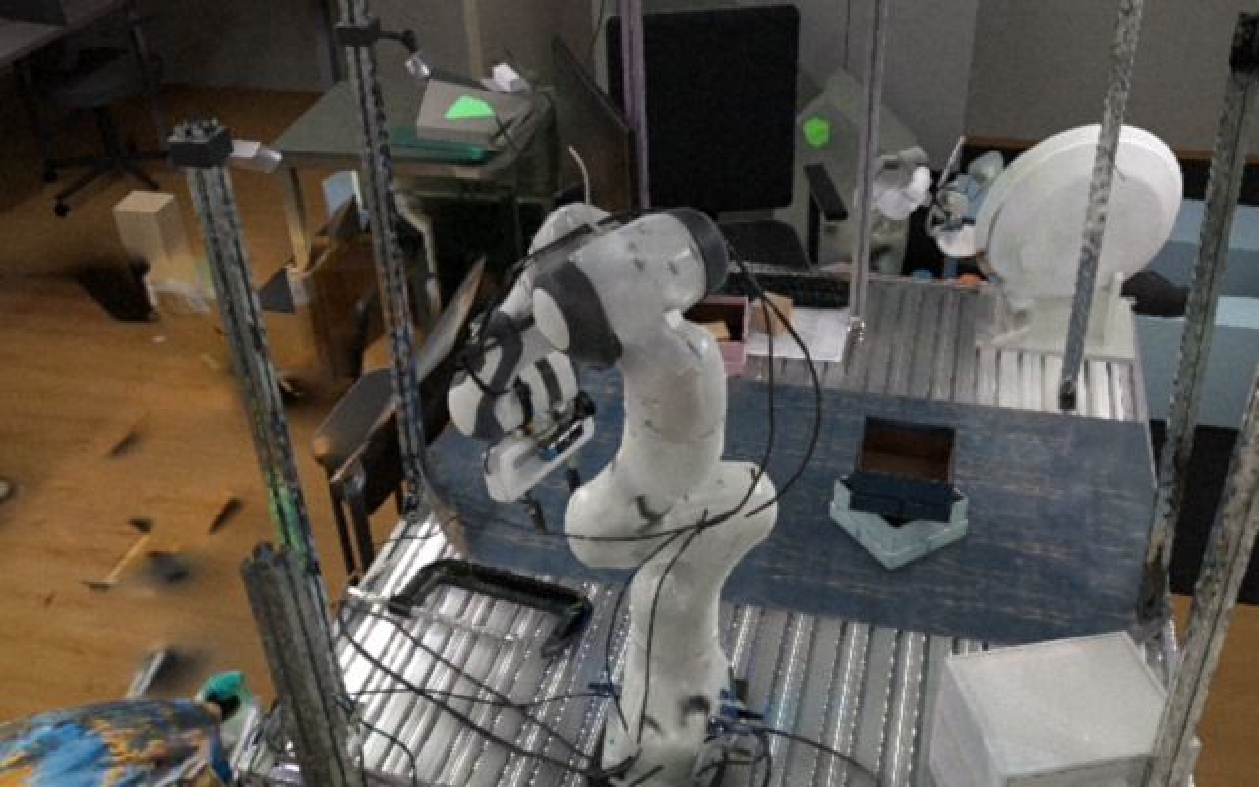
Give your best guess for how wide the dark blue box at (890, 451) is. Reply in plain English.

Best guess: 0.5 feet.

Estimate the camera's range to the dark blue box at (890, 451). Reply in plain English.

I'd estimate 6.6 feet.

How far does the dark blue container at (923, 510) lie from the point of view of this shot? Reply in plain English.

Roughly 6.1 feet from the viewpoint.

